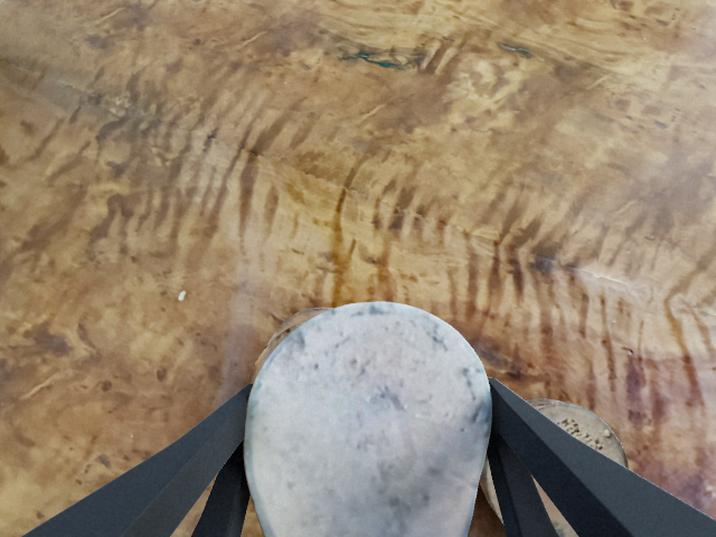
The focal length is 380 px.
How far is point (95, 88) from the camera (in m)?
0.28
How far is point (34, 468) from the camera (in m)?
0.22
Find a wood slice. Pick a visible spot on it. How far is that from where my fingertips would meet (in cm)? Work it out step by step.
Where the fingertips would meet: pixel (369, 397), depth ≈ 11.2 cm
Wood slice: pixel (365, 385), depth ≈ 10.0 cm
Forward = object depth - fingertip depth = 10.0 - 11.2 = -1.2 cm
Right of the fingertips ≈ -0.1 cm
Down from the fingertips ≈ -0.7 cm
Total distance = √(forward² + right² + down²) = √((-1.2)² + (-0.1)² + (-0.7)²) = 1.4 cm
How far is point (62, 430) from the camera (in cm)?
22.0
